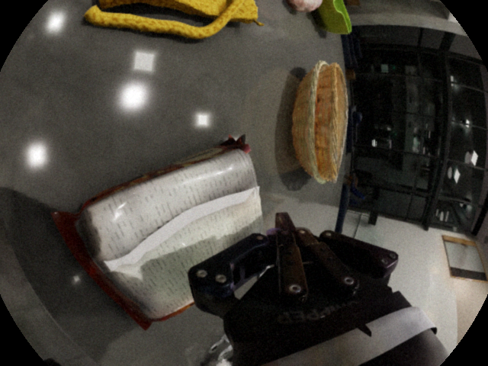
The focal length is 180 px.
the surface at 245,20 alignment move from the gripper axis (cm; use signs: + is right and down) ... -3.3, -21.6
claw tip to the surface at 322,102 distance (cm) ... 17.8
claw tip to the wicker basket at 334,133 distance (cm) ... 14.2
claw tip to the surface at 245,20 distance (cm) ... 22.1
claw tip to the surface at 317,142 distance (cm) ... 14.0
